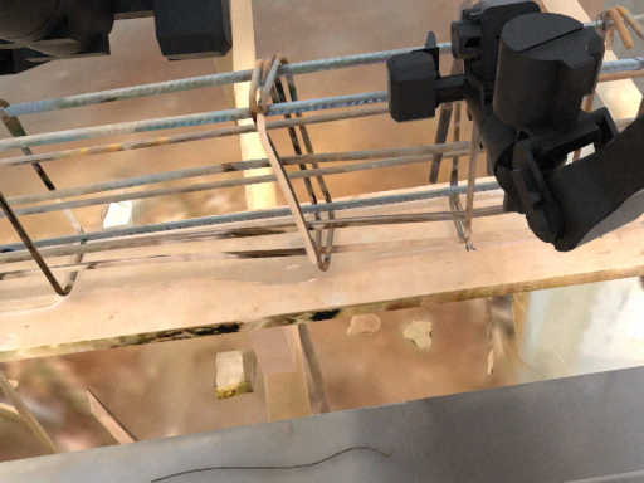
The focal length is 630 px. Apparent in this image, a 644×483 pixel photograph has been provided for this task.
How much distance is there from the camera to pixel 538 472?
1.575ft

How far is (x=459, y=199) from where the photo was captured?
2.737 feet

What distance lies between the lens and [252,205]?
48.09 inches

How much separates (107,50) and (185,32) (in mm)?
49

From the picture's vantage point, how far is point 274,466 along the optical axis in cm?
50.6

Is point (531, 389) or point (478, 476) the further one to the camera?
point (531, 389)

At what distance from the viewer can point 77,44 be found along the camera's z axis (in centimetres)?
35.2

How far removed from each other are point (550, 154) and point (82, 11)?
0.31m

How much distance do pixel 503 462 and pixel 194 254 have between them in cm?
43.2

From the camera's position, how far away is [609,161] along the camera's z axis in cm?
38.6

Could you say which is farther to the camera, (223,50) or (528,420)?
(528,420)

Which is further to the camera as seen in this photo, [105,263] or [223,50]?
[105,263]

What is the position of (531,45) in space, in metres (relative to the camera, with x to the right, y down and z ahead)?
(0.139, -0.130, 0.415)

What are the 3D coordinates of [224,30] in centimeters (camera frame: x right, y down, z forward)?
(-5.7, -12.3, 36.6)

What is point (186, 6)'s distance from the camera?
35.9 cm

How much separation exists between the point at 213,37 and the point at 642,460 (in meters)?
0.43

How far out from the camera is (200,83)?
683 mm
